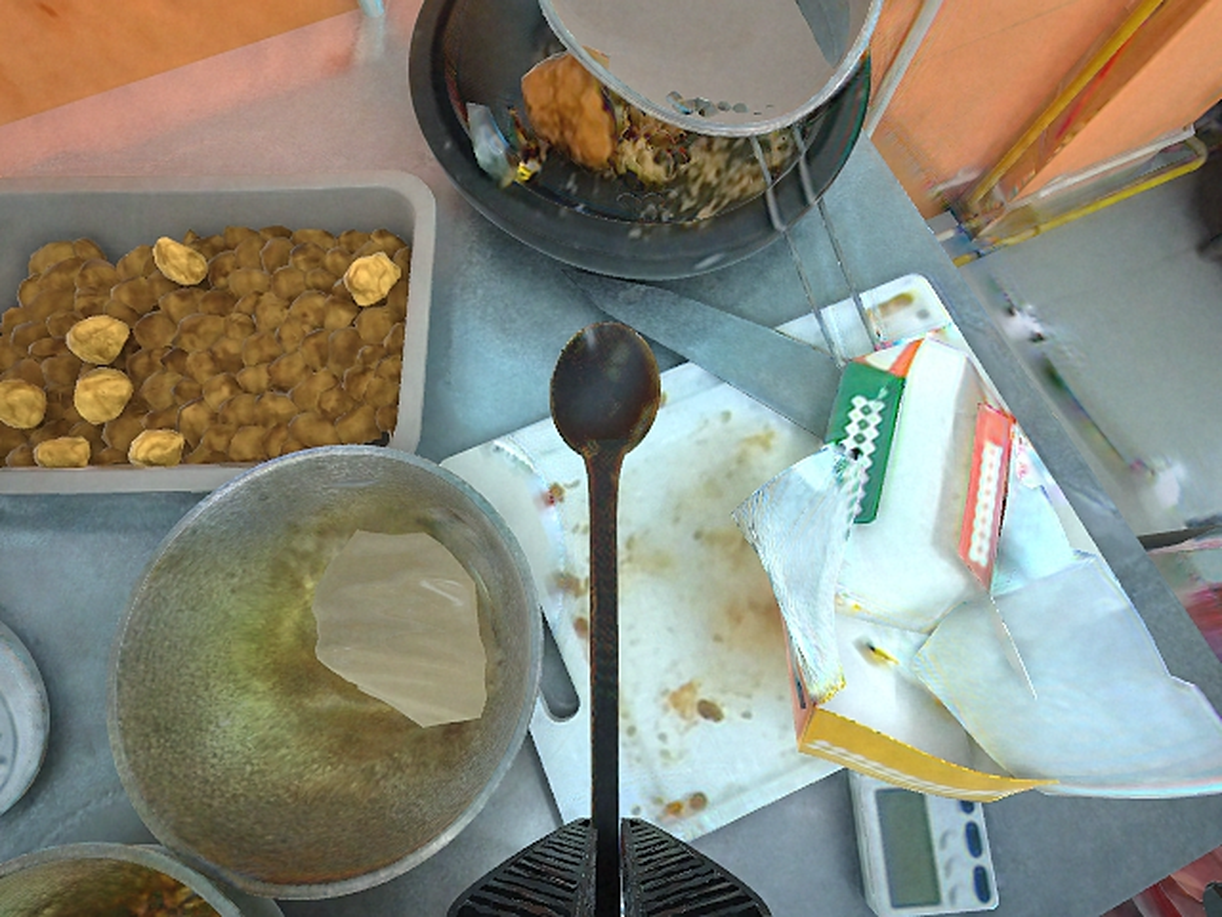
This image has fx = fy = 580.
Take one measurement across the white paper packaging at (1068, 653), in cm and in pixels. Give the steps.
Actual size ≈ 9.7 cm
Endpoints: (968, 731), (1132, 605)
Size in pixels = sqrt((1132 - 968)^2 + (731 - 605)^2) = 207 px
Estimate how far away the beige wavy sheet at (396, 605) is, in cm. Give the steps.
Actual size ≈ 9.3 cm
Endpoints: (390, 535), (406, 716)
Size in pixels = sqrt((406 - 390)^2 + (716 - 535)^2) = 182 px
Depth = focal length * actual size / size in pixels = 580 * 9.3 / 182 = 29.6 cm
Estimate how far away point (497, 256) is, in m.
0.41
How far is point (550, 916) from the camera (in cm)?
11.3
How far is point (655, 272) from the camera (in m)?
0.36
